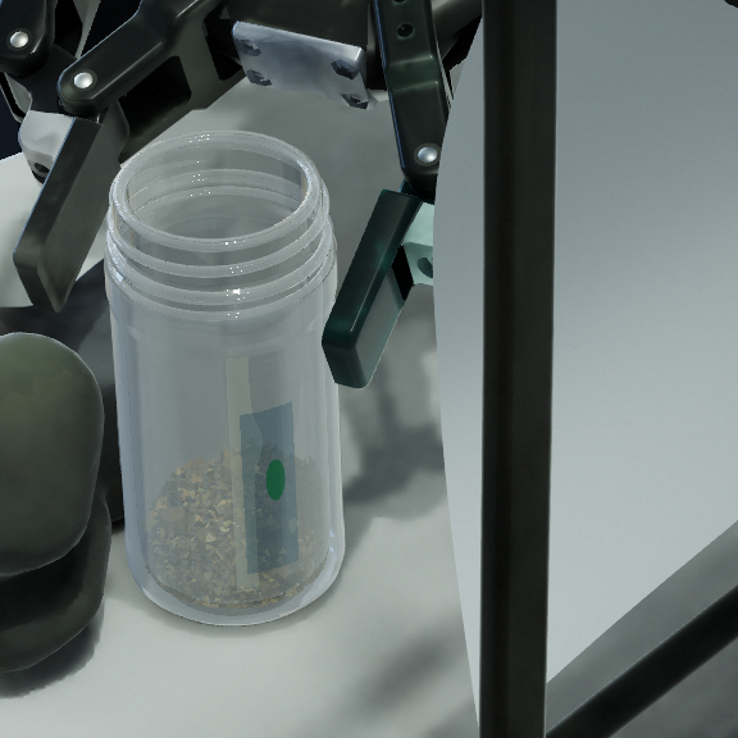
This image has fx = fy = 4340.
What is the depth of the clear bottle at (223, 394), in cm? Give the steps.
Actual span ≈ 10.6 cm
Edges: (217, 129), (230, 625)
Apparent span = √((230 − 217)² + (625 − 129)²) = 496 px
Distance = focal length × actual span ÷ apparent span = 4340 × 10.6 ÷ 496 = 92.8 cm
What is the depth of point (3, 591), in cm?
90.2
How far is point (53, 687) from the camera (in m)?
0.915
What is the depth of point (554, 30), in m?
0.709
